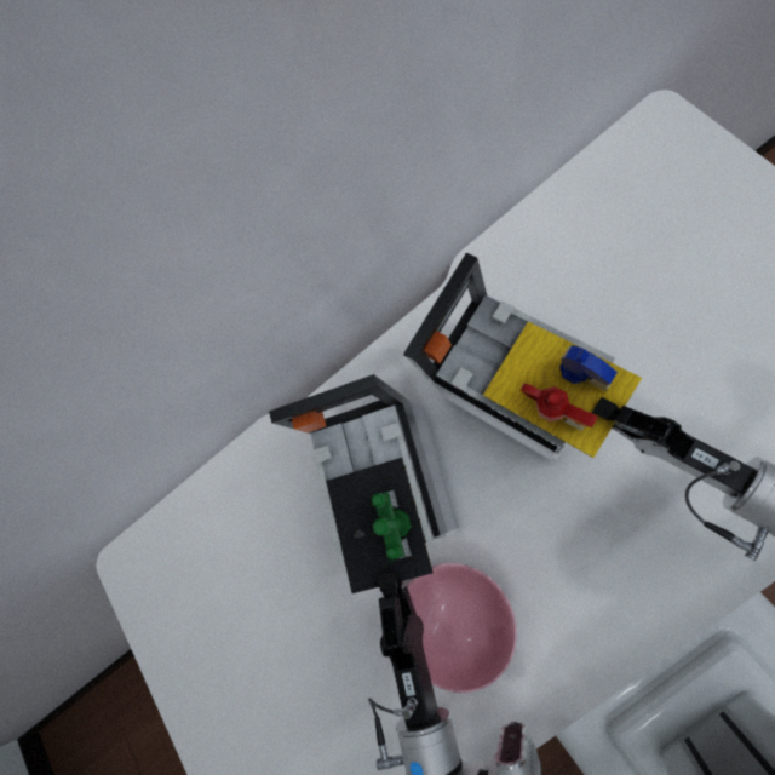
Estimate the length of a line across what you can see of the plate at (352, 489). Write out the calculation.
Actual span ~ 9.5 cm
Edges: (339, 535), (417, 515)
Apparent span = sqrt((417 - 339)**2 + (535 - 515)**2) = 81 px
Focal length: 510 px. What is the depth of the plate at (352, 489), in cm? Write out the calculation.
Depth = focal length * actual span / apparent span = 510 * 9.5 / 81 = 59.8 cm
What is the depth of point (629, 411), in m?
0.50
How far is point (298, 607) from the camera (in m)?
0.77
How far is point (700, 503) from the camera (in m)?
0.65
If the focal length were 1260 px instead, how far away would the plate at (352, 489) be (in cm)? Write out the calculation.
Depth = focal length * actual span / apparent span = 1260 * 9.5 / 81 = 147.8 cm
